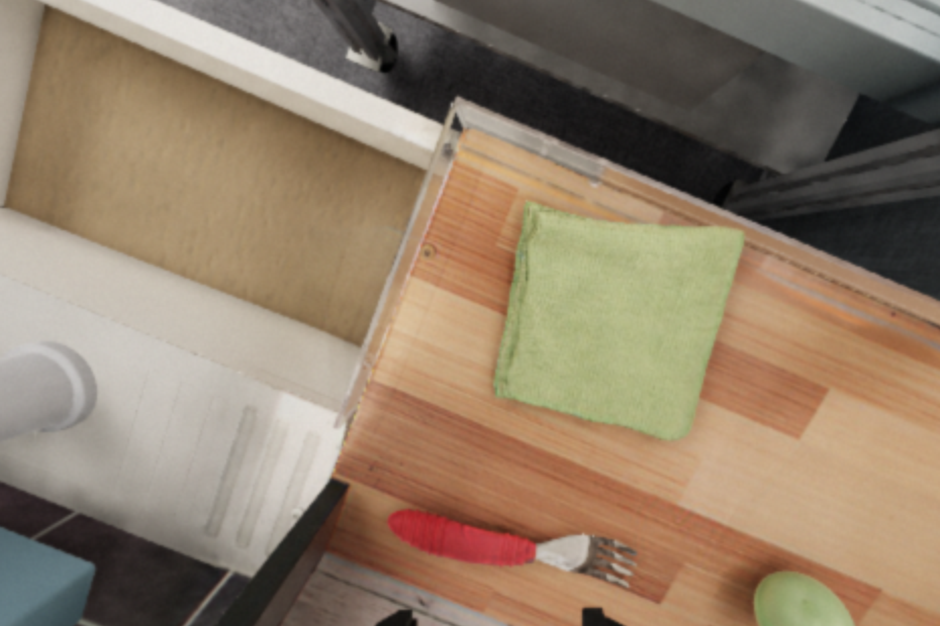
Estimate depth: the green napkin @ 571,338. Measure in centimeters. Use a full sentence.
Answer:
The range from the camera to the green napkin @ 571,338 is 19.4 centimeters.
open gripper how much for the green napkin @ 571,338 in centimeters? Use a full sentence.
Answer:
To fit around the green napkin @ 571,338, the fingers should spread 10.1 centimeters.
